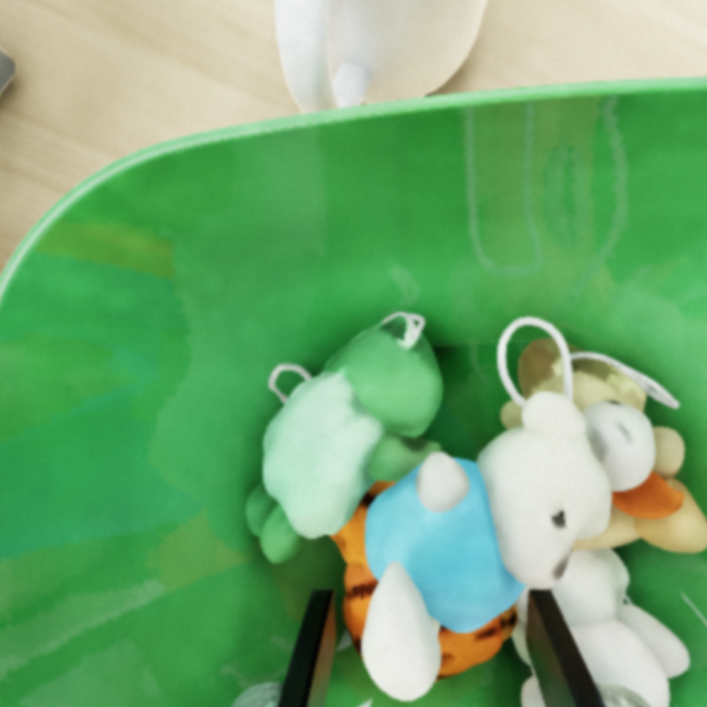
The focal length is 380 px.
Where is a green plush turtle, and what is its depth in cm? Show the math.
Pixel: (365, 430)
Opposite edges: (245, 513), (436, 364)
Apparent span = √((436 - 245)² + (513 - 364)²) = 242 px
True span ≈ 7.3 cm
Depth = focal length · true span / apparent span = 380 · 7.3 / 242 = 11.5 cm
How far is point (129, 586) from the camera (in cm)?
8.9
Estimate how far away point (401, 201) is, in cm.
8.9
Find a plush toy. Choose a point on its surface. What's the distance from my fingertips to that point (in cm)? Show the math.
Where the fingertips would meet: at (429, 599), depth ≈ 12.7 cm
Plush toy: at (515, 496), depth ≈ 9.1 cm
Ahead = object depth - fingertip depth = 9.1 - 12.7 = -3.6 cm
Right of the fingertips ≈ 1.8 cm
Down from the fingertips ≈ -5.0 cm
Distance = √(ahead² + right² + down²) = √((-3.6)² + 1.8² + (-5.0)²) = 6.4 cm
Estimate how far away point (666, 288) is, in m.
0.12
